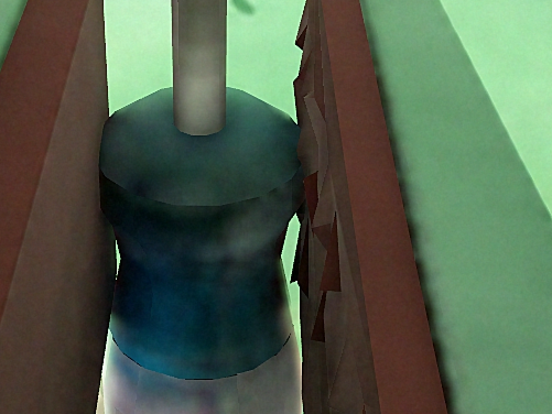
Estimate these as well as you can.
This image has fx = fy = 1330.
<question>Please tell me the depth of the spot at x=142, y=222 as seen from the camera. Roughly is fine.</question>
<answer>Roughly 0.07 m.</answer>
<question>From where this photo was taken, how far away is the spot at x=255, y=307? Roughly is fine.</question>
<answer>Roughly 0.08 m.</answer>
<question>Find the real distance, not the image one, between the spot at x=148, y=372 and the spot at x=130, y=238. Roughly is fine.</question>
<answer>Roughly 0.01 m.</answer>
